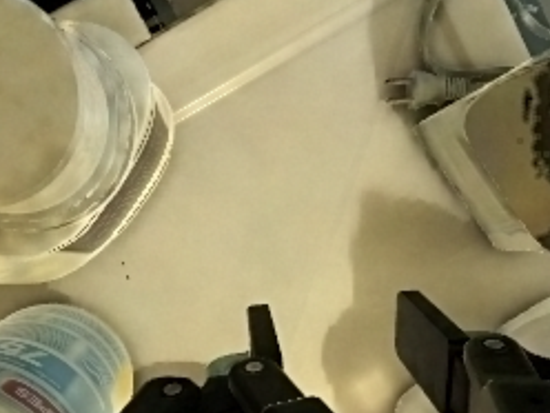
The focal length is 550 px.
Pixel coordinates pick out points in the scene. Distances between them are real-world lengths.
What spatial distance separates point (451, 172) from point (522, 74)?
0.113m

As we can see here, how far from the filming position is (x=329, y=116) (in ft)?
1.282

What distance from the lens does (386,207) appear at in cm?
39.5

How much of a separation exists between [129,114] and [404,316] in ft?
0.384

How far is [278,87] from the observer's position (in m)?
0.386

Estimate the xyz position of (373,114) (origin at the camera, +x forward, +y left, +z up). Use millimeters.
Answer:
(396, -66, 61)

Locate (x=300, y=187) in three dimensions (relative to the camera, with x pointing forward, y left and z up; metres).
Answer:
(0.386, -0.016, 0.011)

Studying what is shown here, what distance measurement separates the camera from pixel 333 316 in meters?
0.387

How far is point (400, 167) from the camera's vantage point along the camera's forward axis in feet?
1.304

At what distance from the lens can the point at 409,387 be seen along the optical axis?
0.395 m

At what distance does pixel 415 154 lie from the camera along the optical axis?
15.73 inches

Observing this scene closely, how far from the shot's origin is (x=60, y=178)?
0.152 meters

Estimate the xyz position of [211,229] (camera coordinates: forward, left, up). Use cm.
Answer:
(37.6, 4.5, -1.7)

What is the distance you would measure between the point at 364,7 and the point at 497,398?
1.119 ft

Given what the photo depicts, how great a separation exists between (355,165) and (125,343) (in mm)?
202

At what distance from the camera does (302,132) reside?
388 mm

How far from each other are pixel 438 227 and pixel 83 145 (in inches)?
11.85
